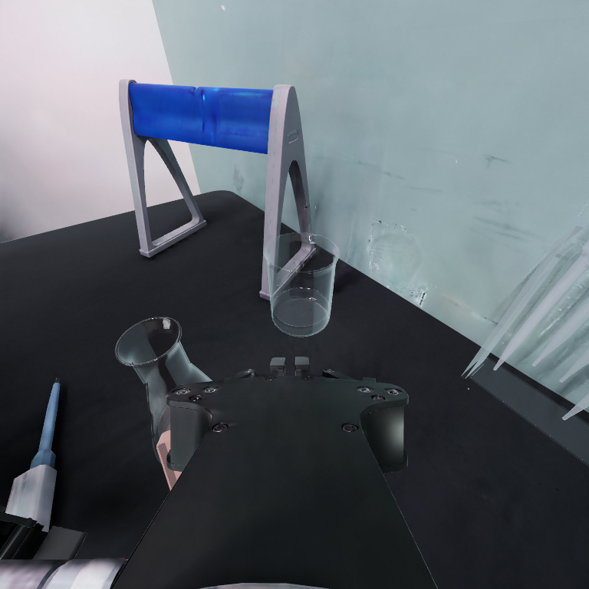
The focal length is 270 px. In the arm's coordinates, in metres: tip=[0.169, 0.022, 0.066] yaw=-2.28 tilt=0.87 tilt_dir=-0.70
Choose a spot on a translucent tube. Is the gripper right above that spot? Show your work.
Translucent tube: pixel (578, 317)
Going straight down, the gripper lands at: (291, 398)
Gap right in the image ≈ 0.241 m
Gap up in the image ≈ 0.063 m
Image right, in the arm's axes = (cos(yaw), sin(yaw)) = (cos(-2.28), sin(-2.28)) = (-0.651, -0.759)
Image up, in the arm's axes = (-sin(yaw), cos(yaw)) = (0.759, -0.651)
Move = gap right × image right + gap up × image up = 0.241 × (-0.651, -0.759) + 0.063 × (0.759, -0.651) = (-0.109, -0.224) m
Target = tip + move = (0.169, 0.022) + (-0.109, -0.224) = (0.060, -0.202) m
Length of the move = √((-0.109)² + (-0.224)²) = 0.249 m
Lined up (within 0.02 m)? 0.249 ≥ 0.02, so no
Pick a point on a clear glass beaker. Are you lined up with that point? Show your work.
Clear glass beaker: pixel (294, 310)
Going straight down, the gripper lands at: (291, 398)
Gap right in the image ≈ 0.002 m
Gap up in the image ≈ 0.150 m
Image right, in the arm's axes = (cos(yaw), sin(yaw)) = (cos(-2.28), sin(-2.28)) = (-0.651, -0.759)
Image up, in the arm's axes = (-sin(yaw), cos(yaw)) = (0.759, -0.651)
Move = gap right × image right + gap up × image up = 0.002 × (-0.651, -0.759) + 0.150 × (0.759, -0.651) = (0.113, -0.099) m
Target = tip + move = (0.169, 0.022) + (0.113, -0.099) = (0.282, -0.077) m
Length of the move = √(0.113² + (-0.099)²) = 0.150 m
Lined up (within 0.02 m)? 0.150 ≥ 0.02, so no
